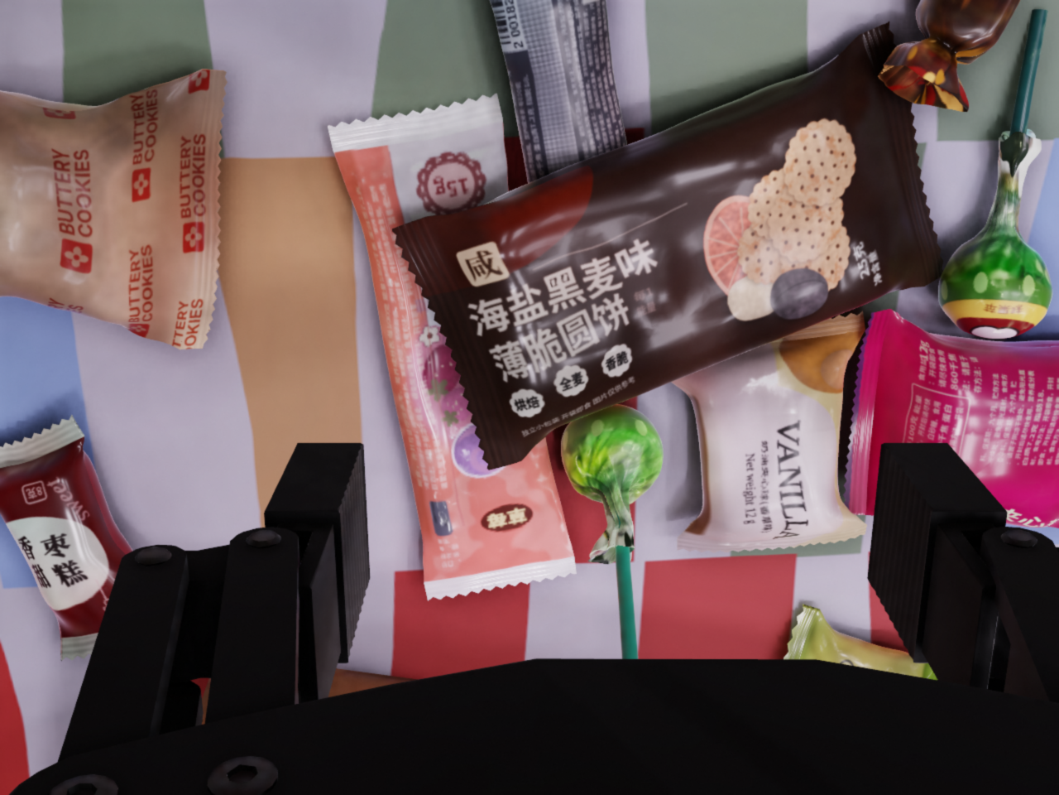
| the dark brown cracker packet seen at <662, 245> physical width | 2.2in |
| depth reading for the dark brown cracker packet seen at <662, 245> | 10.8in |
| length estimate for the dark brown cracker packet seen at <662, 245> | 4.8in |
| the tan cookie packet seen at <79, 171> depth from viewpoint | 9.8in |
